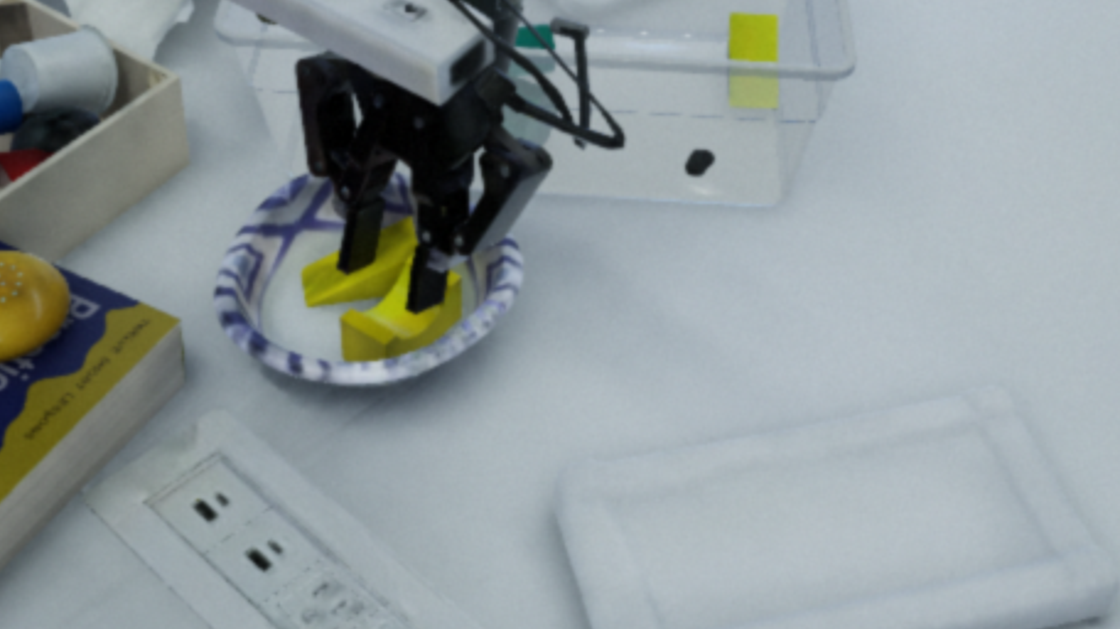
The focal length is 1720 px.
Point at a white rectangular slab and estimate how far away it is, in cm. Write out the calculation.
Location: (745, 544)
Edges: (582, 595), (1060, 489)
Span in the image = √((1060 - 582)² + (595 - 489)²) = 490 px
Actual span ≈ 22.6 cm
Depth = focal length × actual span / span in the image = 1720 × 22.6 / 490 = 79.3 cm
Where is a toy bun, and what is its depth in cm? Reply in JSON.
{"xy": [15, 288], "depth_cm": 79.3}
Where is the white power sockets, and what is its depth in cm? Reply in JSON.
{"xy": [300, 561], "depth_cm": 75.7}
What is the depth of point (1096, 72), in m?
1.077
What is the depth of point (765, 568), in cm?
74.7
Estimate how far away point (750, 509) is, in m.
0.771
